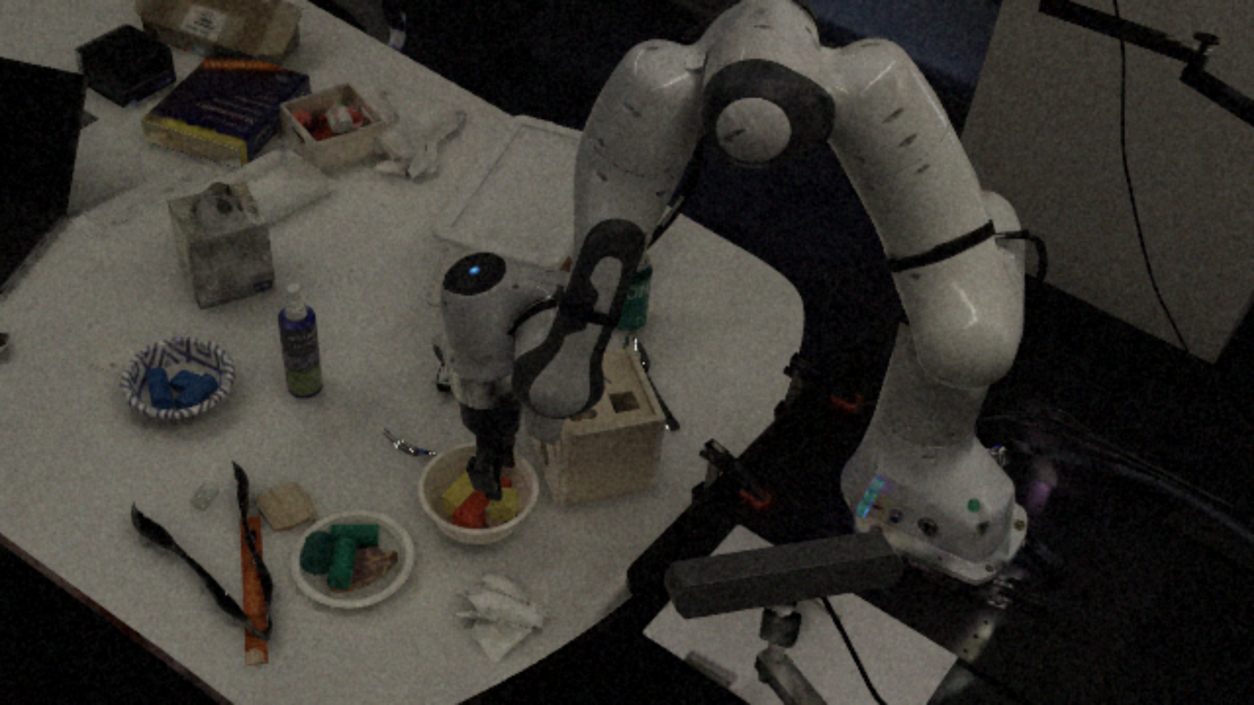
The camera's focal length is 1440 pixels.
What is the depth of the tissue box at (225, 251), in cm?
212.3
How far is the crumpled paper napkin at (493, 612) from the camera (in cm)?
183.9
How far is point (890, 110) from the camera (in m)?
1.326
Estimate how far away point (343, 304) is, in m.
2.165
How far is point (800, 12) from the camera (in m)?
1.375
